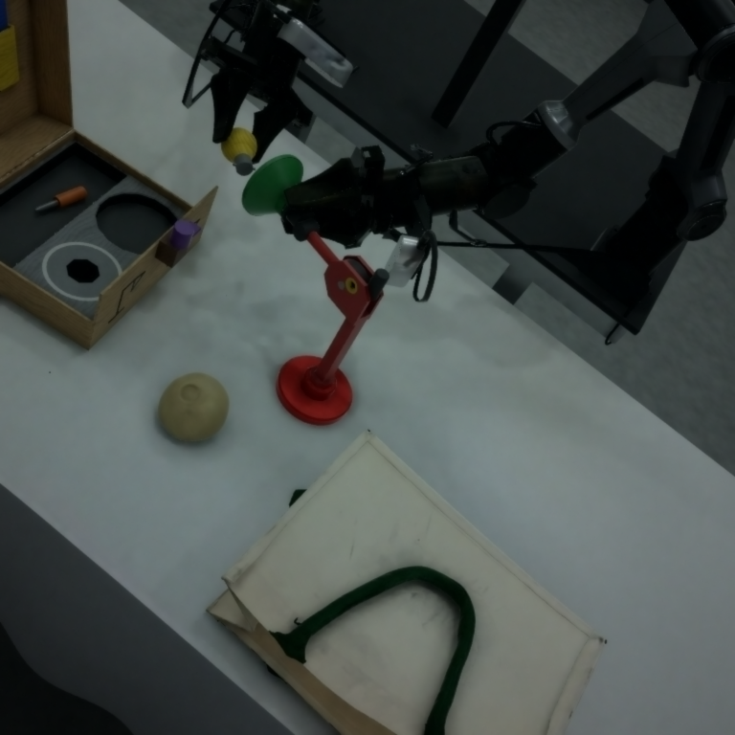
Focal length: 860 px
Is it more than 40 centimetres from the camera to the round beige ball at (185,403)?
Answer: yes
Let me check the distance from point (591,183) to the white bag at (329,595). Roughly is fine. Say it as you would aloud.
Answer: eighty-three centimetres
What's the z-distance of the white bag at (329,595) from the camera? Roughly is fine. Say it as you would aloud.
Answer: seventy-five centimetres
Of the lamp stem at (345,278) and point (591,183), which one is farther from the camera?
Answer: point (591,183)
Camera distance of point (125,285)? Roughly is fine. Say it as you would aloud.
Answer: eighty-six centimetres
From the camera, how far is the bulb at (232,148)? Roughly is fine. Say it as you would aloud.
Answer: eighty-nine centimetres
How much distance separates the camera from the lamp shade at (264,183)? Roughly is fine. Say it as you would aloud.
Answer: eighty-five centimetres
